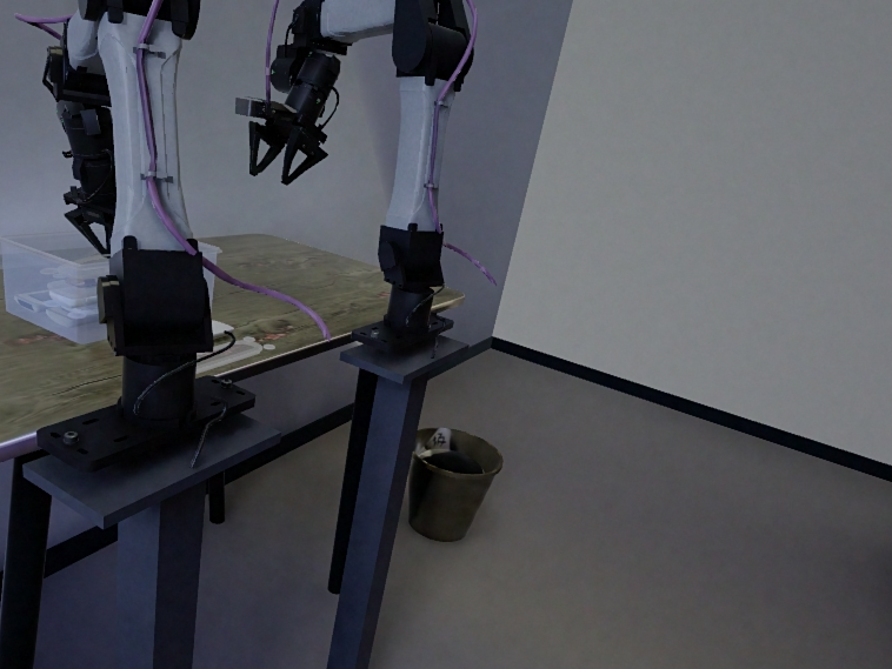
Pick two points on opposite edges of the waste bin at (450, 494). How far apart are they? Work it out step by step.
Real span ≈ 32.7 cm
Edges: (440, 542), (463, 431)
Span in pixels = √((463 - 440)² + (542 - 431)²) = 113 px
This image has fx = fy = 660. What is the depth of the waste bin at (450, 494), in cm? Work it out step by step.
Depth = focal length × real span / span in pixels = 660 × 32.7 / 113 = 191.0 cm
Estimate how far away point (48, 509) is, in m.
0.737
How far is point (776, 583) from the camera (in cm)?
190.9
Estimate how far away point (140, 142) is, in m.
0.547
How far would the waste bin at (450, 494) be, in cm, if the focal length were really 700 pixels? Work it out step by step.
Depth = focal length × real span / span in pixels = 700 × 32.7 / 113 = 202.6 cm
